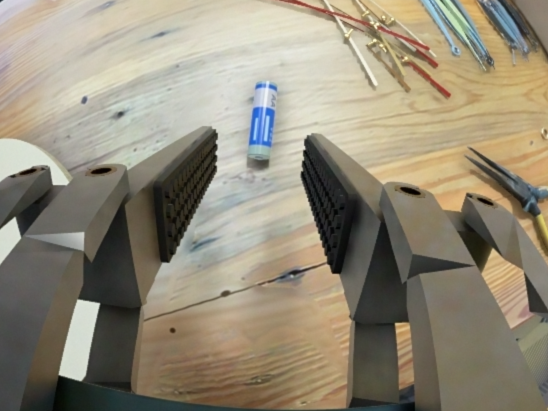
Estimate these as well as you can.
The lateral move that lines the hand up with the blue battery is 0.2 cm to the right.
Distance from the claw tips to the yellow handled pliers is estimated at 22.6 cm.
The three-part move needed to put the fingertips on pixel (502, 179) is 18.2 cm to the right, 1.9 cm down and 5.2 cm forward.
